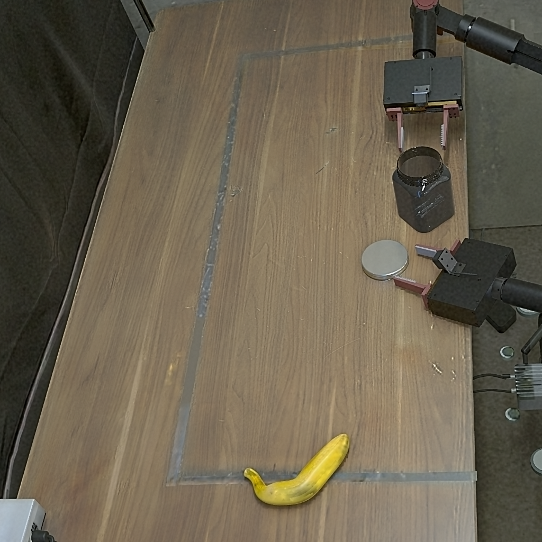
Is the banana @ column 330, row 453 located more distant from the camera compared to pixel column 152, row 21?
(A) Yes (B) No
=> B
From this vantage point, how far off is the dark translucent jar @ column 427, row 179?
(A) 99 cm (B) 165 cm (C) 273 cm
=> B
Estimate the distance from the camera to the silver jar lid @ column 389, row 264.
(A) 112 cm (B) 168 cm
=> B
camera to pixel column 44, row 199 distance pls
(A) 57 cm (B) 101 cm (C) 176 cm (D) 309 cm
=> C
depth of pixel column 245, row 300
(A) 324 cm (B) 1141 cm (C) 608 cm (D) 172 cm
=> D
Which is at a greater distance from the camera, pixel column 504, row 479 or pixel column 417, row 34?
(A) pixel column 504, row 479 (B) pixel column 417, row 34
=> A
